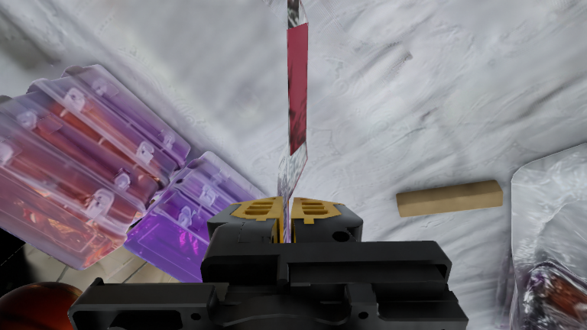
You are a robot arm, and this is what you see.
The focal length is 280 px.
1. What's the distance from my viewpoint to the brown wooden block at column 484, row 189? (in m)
0.335 meters.
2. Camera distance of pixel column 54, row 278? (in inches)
51.3 inches.
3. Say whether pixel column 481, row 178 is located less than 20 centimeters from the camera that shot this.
No.
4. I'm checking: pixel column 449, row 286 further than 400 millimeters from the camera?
Yes.
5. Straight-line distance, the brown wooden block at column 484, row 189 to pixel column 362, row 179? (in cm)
14.2 centimeters.
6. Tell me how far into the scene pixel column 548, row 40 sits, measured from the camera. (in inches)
9.8 inches.
